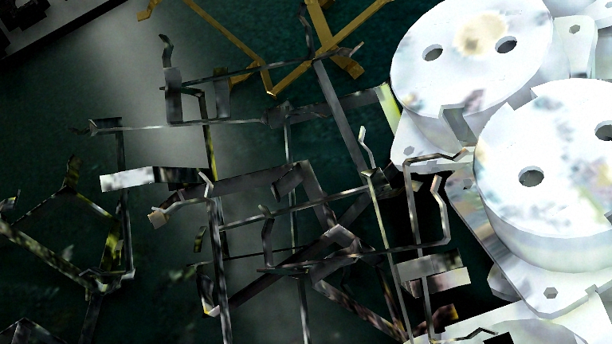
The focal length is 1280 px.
- How far is the white flanged housing at (560, 228) from the dark bent strip at (6, 236)?
1) 15 cm 2) 7 cm
- 1) 15 cm
- Find the depth of the dark bent strip at (6, 236).
1) 34 cm 2) 51 cm
- 1) 34 cm
- Give me the range from the camera to the white flanged housing at (560, 228).
1) 13 cm 2) 26 cm
- 2) 26 cm
- depth check: pixel (518, 120) vs pixel (216, 291), which is farther
1) pixel (518, 120) 2) pixel (216, 291)
- 2) pixel (216, 291)
- I want to know how far pixel (288, 82) is from the camera.
1) 275 cm 2) 141 cm 3) 73 cm 4) 37 cm
- 4) 37 cm
- Is pixel (221, 77) nearer to the point the photo was taken from than pixel (555, 140)?
1) No 2) Yes
- 1) No
- Pixel (47, 155) — depth?
1) 41 cm 2) 70 cm 3) 24 cm
- 1) 41 cm
